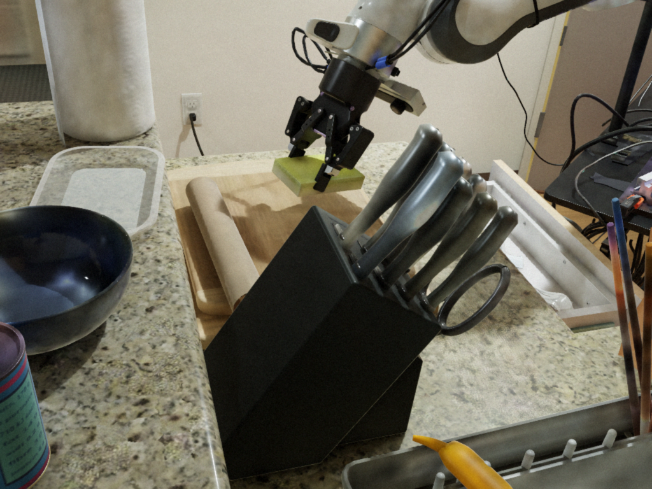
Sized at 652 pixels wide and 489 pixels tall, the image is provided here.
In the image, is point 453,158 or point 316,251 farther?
point 316,251

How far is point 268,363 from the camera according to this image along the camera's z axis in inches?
23.87

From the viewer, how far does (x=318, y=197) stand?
40.86 inches

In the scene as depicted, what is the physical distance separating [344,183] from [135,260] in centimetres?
34.0

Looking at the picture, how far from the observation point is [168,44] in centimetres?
222.4

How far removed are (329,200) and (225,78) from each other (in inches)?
56.73

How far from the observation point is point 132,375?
59.5 centimetres

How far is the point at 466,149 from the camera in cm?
277.7

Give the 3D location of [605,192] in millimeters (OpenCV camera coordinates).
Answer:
(583, -108, 1429)

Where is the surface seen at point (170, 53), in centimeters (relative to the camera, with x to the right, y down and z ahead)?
(-50.7, -62.4, 224.3)

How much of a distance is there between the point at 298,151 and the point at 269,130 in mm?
1555

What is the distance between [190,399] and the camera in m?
0.576

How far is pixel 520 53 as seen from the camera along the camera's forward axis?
2.601 meters

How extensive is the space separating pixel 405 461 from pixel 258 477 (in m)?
0.155

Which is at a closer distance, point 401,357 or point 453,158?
point 453,158

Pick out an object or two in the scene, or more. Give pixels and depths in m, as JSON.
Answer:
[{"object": "yellow green sponge", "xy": [304, 169], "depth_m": 0.950}, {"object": "knife", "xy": [425, 202], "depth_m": 0.537}, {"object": "light brown cylinder", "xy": [231, 243], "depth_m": 0.841}, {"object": "paper towel roll", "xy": [109, 62], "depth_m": 0.908}]

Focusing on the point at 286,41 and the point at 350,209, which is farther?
the point at 286,41

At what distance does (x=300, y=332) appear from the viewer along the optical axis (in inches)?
23.01
